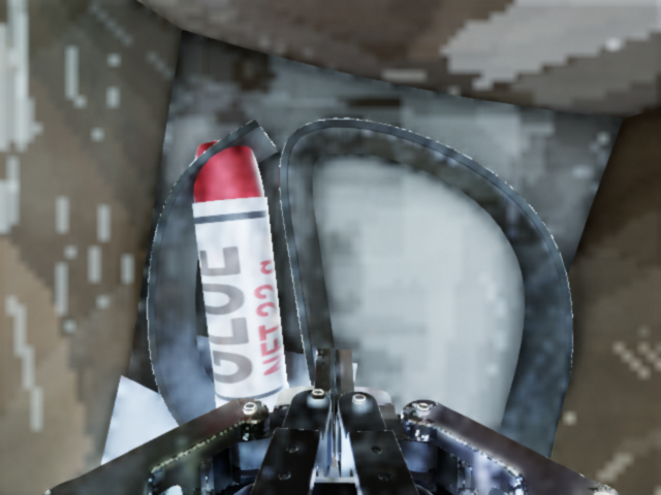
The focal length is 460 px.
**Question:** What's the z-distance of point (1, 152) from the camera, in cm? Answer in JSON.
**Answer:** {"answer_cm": 12.4}

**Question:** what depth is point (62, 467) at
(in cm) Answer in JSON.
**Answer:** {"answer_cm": 19.0}

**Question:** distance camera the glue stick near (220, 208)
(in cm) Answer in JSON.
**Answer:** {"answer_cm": 20.4}

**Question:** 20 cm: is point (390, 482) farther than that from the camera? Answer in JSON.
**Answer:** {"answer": false}

